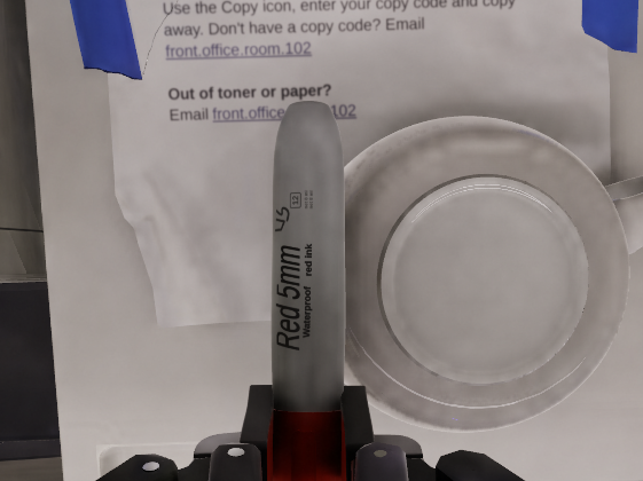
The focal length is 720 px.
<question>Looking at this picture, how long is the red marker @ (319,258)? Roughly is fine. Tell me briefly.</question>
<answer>My estimate is 9 cm.</answer>
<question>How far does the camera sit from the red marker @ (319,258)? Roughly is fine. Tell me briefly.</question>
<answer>It's roughly 20 cm from the lens.</answer>
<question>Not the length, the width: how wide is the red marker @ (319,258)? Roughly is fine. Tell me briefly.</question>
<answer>I'd estimate 2 cm.</answer>
